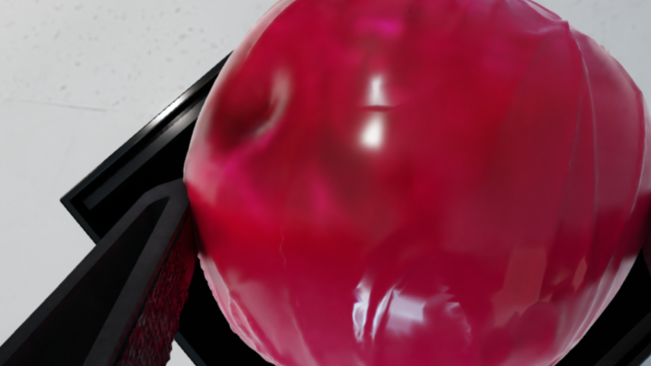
What's the z-distance of the surface at (387,316) from the camera?
~9.6 cm
What is the depth value of the red fruit at (461,249)?
~9.1 cm
Quick check: how far is the surface at (598,84) from the red fruit at (461,249)?
~3.3 cm
Not the pixel distance, the real one: how far is the surface at (593,280) from the surface at (387,316)?
~3.0 cm
